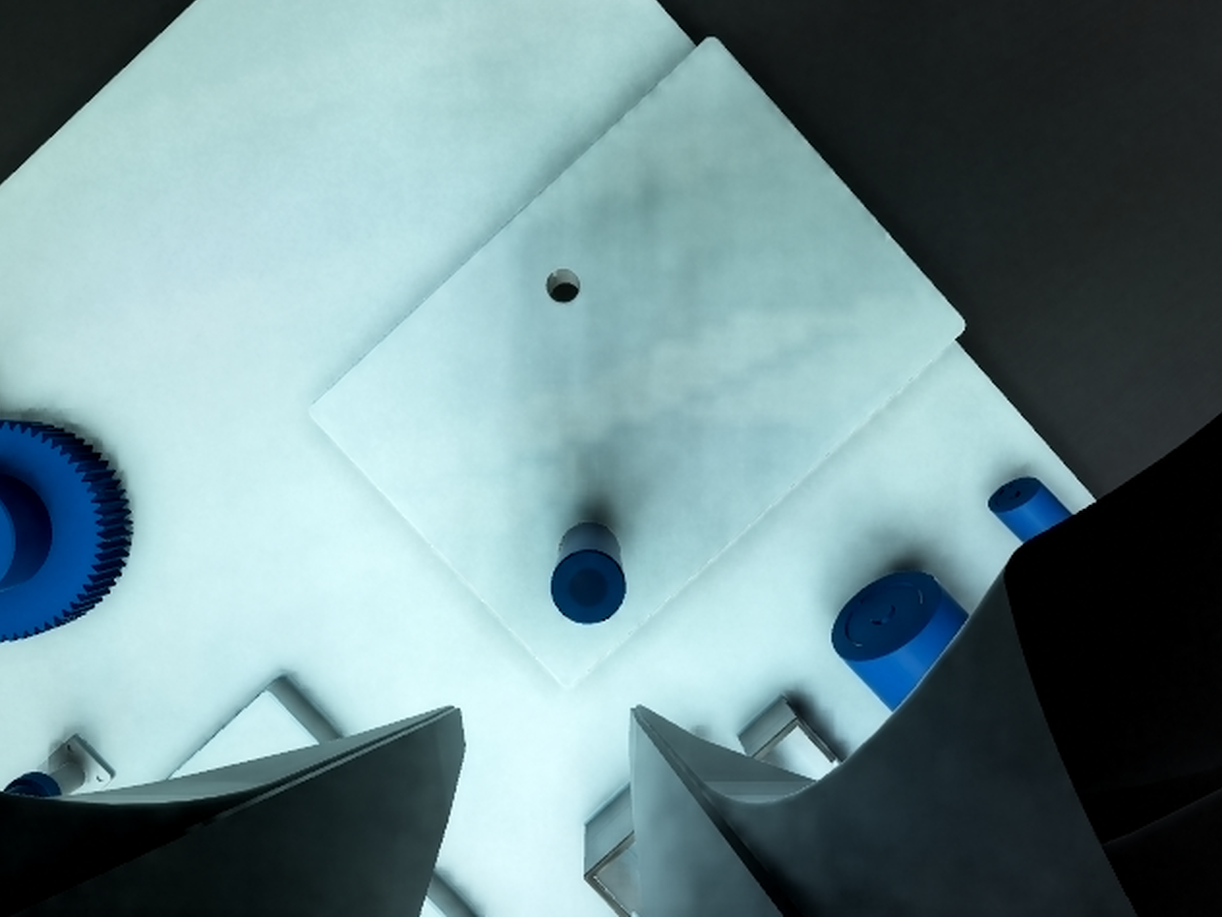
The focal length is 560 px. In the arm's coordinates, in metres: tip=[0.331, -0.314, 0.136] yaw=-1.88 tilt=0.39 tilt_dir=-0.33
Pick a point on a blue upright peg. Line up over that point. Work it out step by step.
Blue upright peg: pixel (582, 585)
Spot straight below the gripper: (560, 640)
Offset right in the image ≈ 0.007 m
Offset up in the image ≈ 0.025 m
Image right, in the arm's axes = (cos(yaw), sin(yaw)) = (cos(-1.88), sin(-1.88)) = (-0.304, -0.953)
Image up, in the arm's axes = (-sin(yaw), cos(yaw)) = (0.953, -0.304)
Move = offset right × image right + offset up × image up = 0.007 × (-0.304, -0.953) + 0.025 × (0.953, -0.304) = (0.022, -0.014) m
Goal = tip + move = (0.331, -0.314) + (0.022, -0.014) = (0.353, -0.328) m
Length of the move = √(0.022² + (-0.014)²) = 0.026 m
Already lined up (within 0.02 m)? 0.026 ≥ 0.02, so no
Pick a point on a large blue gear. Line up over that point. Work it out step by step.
Large blue gear: pixel (24, 492)
Spot straight below the gripper: (560, 640)
Offset right in the image ≈ -0.146 m
Offset up in the image ≈ 0.040 m
Image right, in the arm's axes = (cos(yaw), sin(yaw)) = (cos(-1.88), sin(-1.88)) = (-0.304, -0.953)
Image up, in the arm's axes = (-sin(yaw), cos(yaw)) = (0.953, -0.304)
Move = offset right × image right + offset up × image up = -0.146 × (-0.304, -0.953) + 0.040 × (0.953, -0.304) = (0.083, 0.127) m
Goal = tip + move = (0.331, -0.314) + (0.083, 0.127) = (0.414, -0.187) m
Length of the move = √(0.083² + 0.127²) = 0.152 m
Already lined up (within 0.02 m)? 0.152 ≥ 0.02, so no
